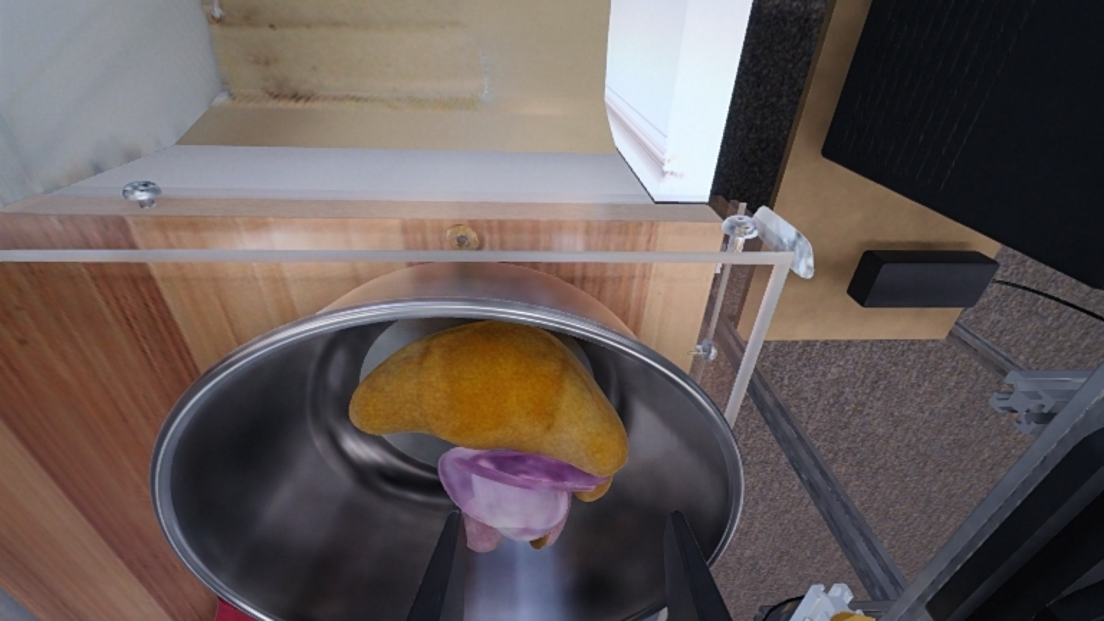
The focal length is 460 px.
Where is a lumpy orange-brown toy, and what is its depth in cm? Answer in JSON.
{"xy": [516, 394], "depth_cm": 10.0}
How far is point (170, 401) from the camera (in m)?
0.131
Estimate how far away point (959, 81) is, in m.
0.312
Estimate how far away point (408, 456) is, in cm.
14.6
